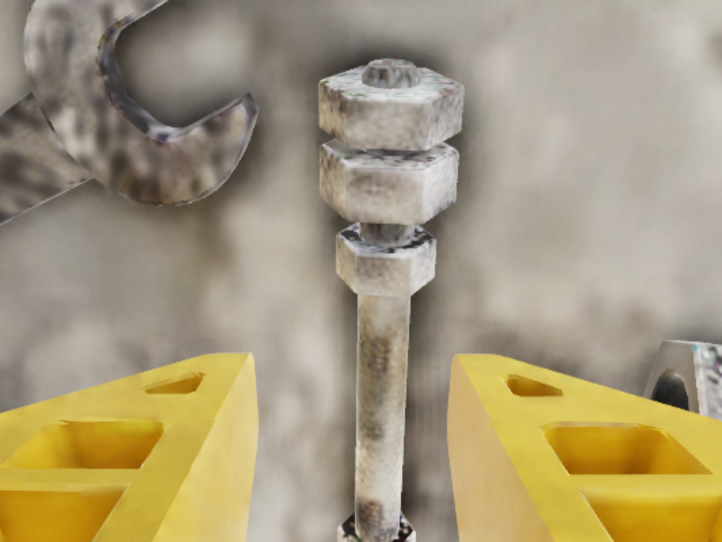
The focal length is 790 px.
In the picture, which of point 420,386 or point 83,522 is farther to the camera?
point 420,386

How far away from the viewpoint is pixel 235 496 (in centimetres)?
8.5

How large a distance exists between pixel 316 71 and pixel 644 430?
50 millimetres

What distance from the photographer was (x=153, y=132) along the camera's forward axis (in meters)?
0.088

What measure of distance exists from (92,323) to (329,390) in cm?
3.3

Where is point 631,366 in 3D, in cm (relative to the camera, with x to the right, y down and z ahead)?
(3.5, 1.2, 10.2)

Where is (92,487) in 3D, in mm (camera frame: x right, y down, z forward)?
(-21, 17, 60)

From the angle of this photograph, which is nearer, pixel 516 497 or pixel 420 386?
pixel 516 497

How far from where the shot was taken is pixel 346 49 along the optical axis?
0.283 ft

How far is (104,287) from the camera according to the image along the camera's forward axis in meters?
0.101

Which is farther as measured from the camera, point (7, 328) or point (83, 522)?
point (7, 328)

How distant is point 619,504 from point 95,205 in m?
0.068

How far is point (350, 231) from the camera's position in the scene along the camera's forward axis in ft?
0.296

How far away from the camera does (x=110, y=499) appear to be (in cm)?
6.1

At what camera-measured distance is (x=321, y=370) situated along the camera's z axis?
0.106 metres

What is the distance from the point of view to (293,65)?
0.287ft

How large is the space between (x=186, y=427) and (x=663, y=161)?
6.0cm
